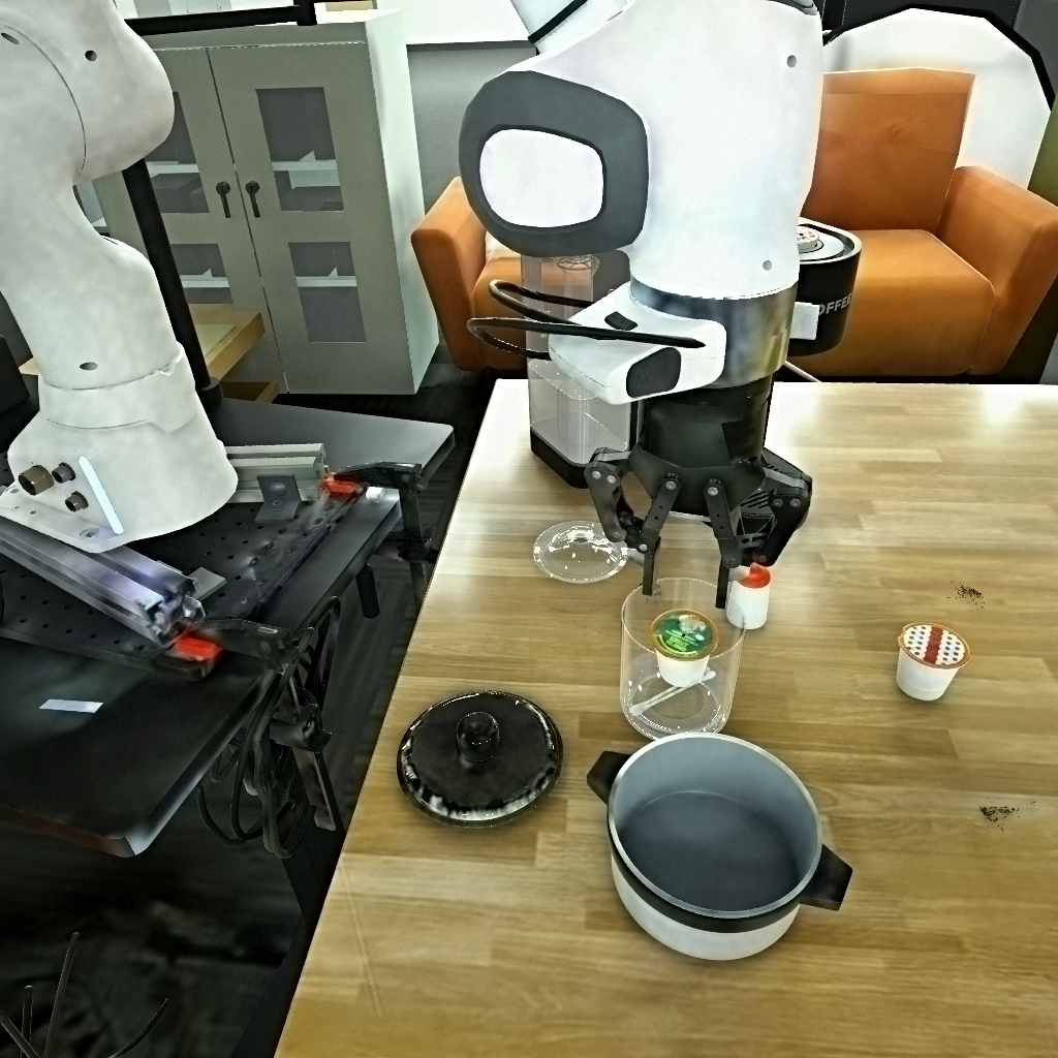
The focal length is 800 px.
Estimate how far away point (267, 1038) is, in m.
1.048
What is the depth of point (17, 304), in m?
0.612
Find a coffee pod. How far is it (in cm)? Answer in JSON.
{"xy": [929, 642], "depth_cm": 61.4}
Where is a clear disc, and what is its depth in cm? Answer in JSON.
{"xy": [585, 548], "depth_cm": 77.0}
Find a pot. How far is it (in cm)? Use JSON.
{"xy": [707, 880], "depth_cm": 51.0}
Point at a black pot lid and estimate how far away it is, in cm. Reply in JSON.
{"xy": [462, 777], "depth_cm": 56.5}
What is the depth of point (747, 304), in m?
0.395
